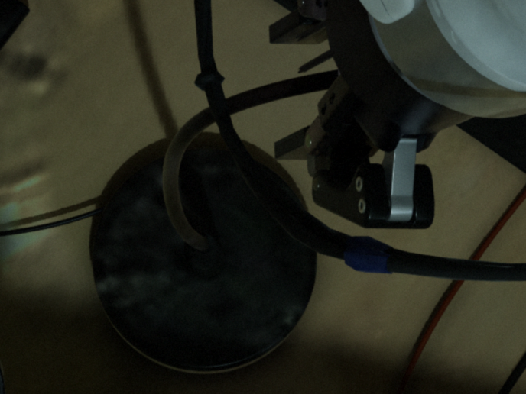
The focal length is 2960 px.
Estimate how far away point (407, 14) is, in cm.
98.0
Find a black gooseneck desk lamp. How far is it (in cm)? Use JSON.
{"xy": [199, 261], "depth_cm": 152.5}
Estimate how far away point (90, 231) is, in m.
1.590
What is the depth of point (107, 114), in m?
1.601
